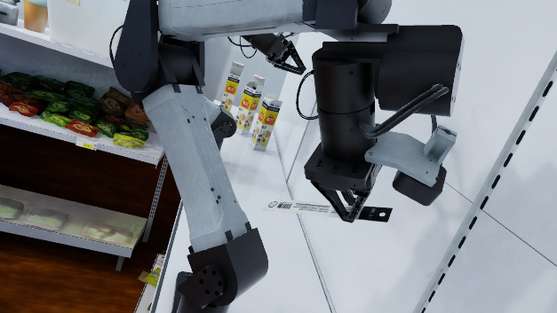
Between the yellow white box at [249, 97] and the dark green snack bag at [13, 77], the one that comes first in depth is the yellow white box.
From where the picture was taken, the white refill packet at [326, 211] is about 468 mm away.
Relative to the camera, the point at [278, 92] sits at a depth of 2283 mm.
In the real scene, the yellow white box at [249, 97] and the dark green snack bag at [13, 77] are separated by 1296 mm, point to point.
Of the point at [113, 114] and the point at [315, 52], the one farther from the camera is the point at [113, 114].
